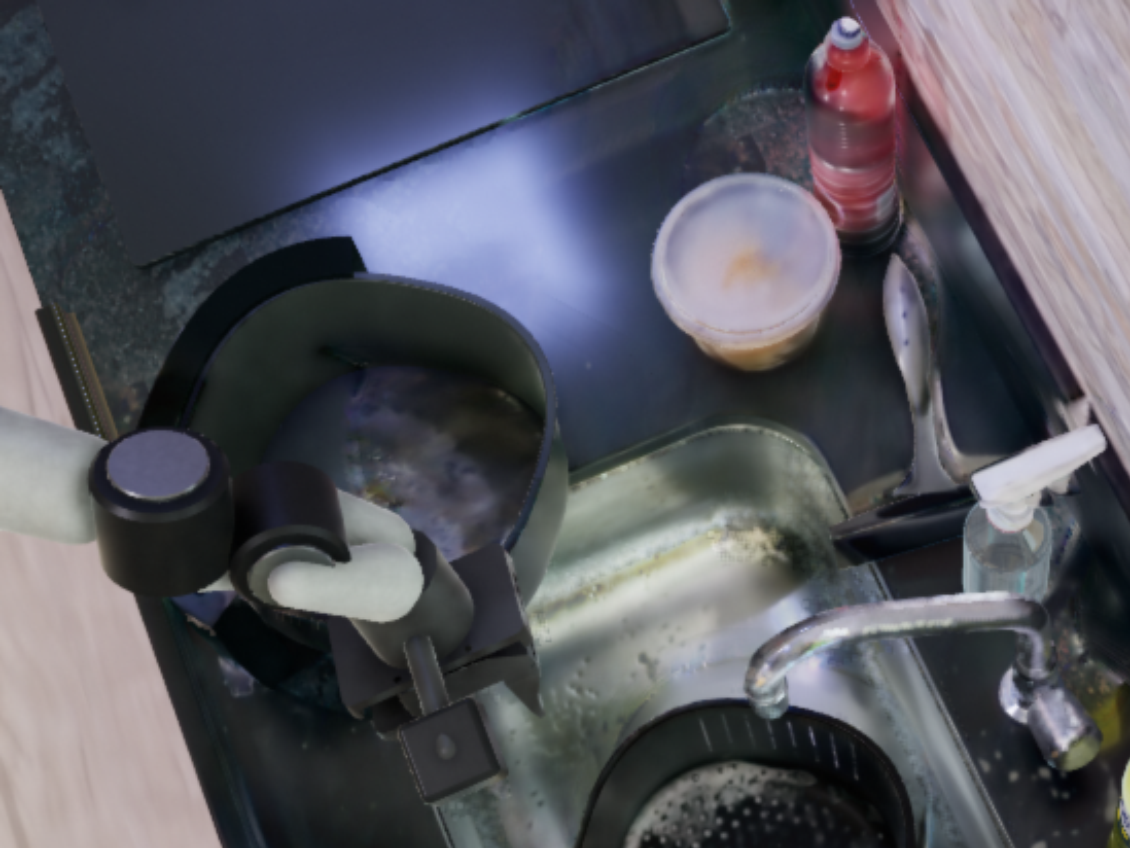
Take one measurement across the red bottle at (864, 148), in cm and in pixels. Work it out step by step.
Physical span ≈ 5.6 cm
Edges: (809, 152), (896, 146)
Span in pixels = √((896 − 809)² + (152 − 146)²) = 87 px
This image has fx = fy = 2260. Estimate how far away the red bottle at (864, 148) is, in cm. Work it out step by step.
Distance = focal length × physical span ÷ span in pixels = 2260 × 5.6 ÷ 87 = 145.5 cm
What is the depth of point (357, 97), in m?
1.58
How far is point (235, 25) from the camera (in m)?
1.61
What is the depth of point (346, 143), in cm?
156.7
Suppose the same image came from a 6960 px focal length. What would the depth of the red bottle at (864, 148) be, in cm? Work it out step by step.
Distance = focal length × physical span ÷ span in pixels = 6960 × 5.6 ÷ 87 = 448.0 cm
